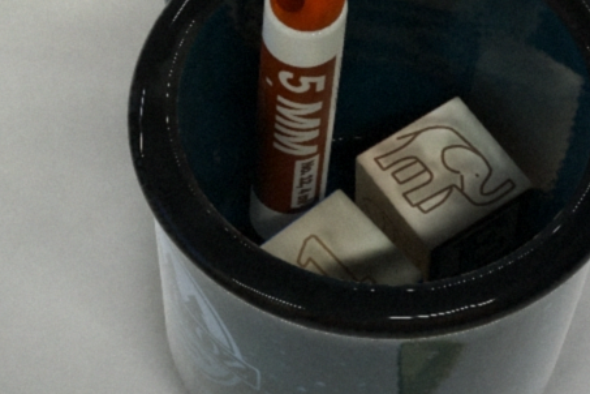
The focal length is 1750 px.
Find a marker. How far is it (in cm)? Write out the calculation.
Pixel: (298, 168)
Opposite edges: (256, 114), (333, 122)
Apparent size = √((333 − 256)² + (122 − 114)²) = 77 px
Physical size ≈ 1.7 cm
Distance from the camera = focal length × physical size / apparent size = 1750 × 1.7 / 77 = 38.6 cm
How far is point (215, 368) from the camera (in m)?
0.380
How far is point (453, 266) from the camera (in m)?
0.405
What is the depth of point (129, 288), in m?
0.433
